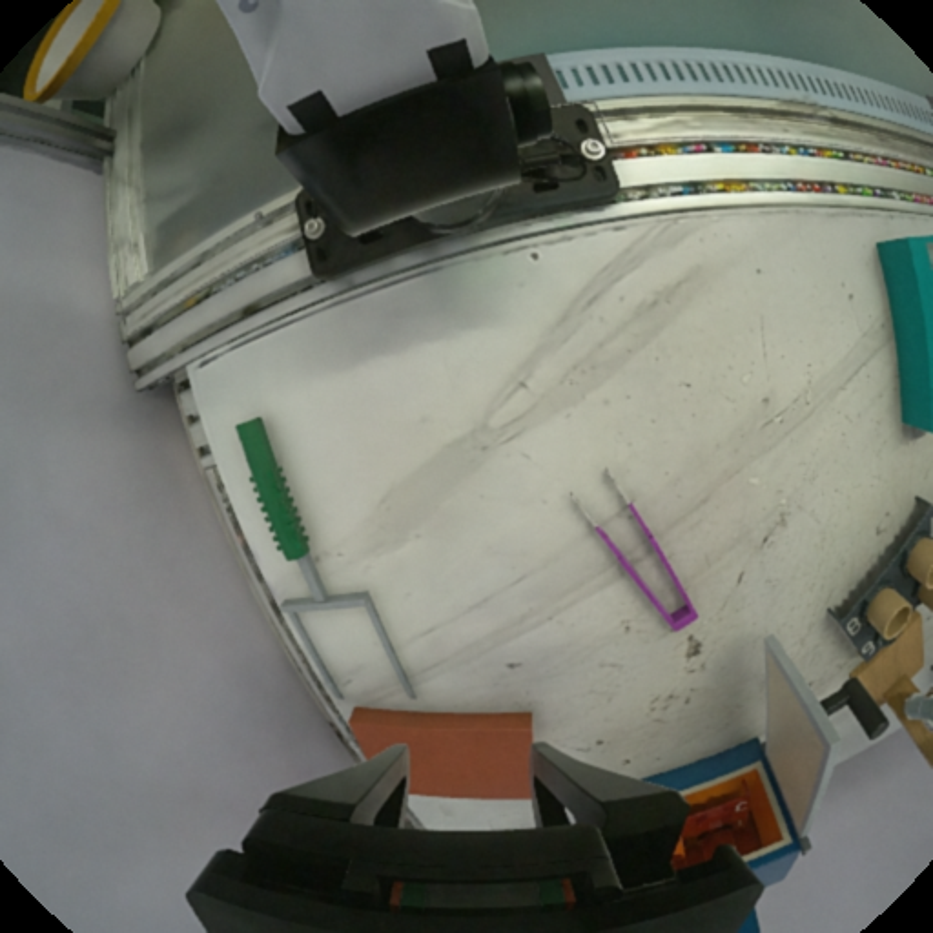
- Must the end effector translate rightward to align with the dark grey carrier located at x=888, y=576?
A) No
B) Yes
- B) Yes
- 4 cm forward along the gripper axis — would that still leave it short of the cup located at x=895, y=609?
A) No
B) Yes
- B) Yes
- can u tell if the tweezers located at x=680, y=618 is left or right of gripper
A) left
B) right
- B) right
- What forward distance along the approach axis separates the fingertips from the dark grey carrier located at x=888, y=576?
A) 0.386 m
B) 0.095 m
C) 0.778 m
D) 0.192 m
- B) 0.095 m
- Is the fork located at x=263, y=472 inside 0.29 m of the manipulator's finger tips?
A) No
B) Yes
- B) Yes
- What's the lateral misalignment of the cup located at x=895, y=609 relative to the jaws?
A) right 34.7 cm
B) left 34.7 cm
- A) right 34.7 cm
